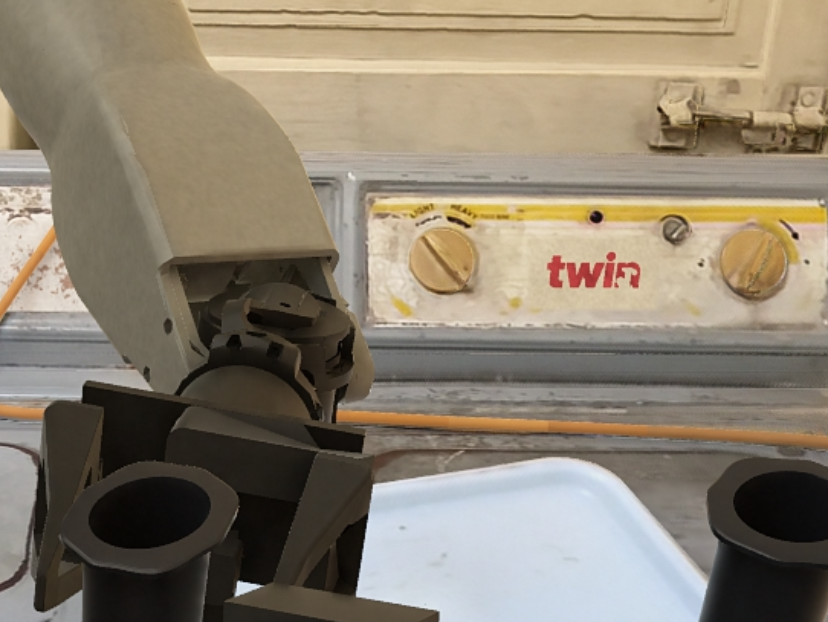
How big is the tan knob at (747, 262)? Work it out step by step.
Actual size ≈ 5.1 cm
Edges: (719, 262), (785, 262)
Apparent size = 785 − 719 = 66 px
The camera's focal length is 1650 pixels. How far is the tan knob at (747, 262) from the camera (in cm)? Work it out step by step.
Depth = focal length × actual size ÷ apparent size = 1650 × 5.1 ÷ 66 = 127.5 cm
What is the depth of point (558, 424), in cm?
119.1
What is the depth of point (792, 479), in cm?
47.7
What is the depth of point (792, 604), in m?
0.458
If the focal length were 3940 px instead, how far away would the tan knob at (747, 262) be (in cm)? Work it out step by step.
Depth = focal length × actual size ÷ apparent size = 3940 × 5.1 ÷ 66 = 304.5 cm
